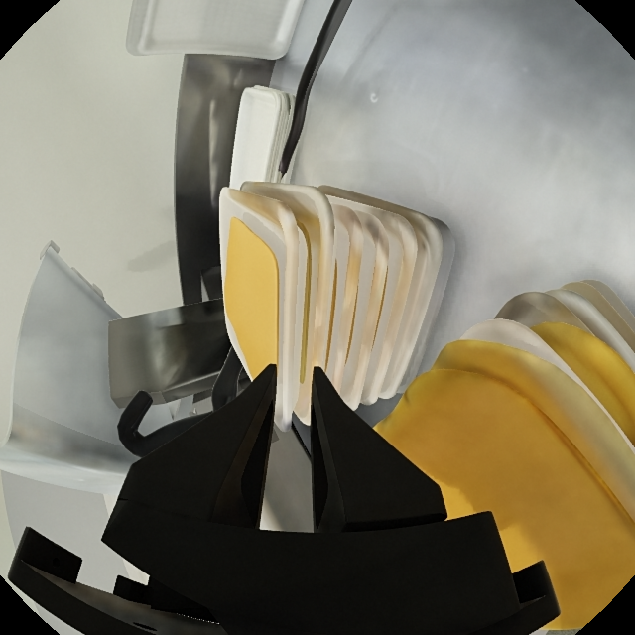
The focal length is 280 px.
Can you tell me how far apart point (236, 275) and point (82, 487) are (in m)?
0.280

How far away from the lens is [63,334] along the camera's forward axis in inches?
8.81

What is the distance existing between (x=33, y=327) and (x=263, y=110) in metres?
0.347

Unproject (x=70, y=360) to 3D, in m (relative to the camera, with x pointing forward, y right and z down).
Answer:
(0.218, -0.264, 0.046)

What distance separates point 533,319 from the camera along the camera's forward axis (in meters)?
0.069

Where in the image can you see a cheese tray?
(273, 270)

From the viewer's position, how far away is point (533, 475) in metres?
0.061

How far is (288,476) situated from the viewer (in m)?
0.263

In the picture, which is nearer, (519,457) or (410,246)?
(519,457)

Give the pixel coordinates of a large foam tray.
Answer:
(261, 126)

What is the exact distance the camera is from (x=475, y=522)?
3.4 centimetres

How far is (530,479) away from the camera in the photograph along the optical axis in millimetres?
62

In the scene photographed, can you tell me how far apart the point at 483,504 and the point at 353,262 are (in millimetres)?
114

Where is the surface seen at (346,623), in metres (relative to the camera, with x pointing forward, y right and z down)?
(0.023, 0.004, 0.043)

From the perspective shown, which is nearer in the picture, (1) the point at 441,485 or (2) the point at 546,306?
(2) the point at 546,306

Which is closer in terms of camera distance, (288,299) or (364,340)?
(288,299)

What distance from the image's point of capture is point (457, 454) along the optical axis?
0.088 m

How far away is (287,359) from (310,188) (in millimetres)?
75

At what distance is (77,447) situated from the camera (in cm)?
16.0
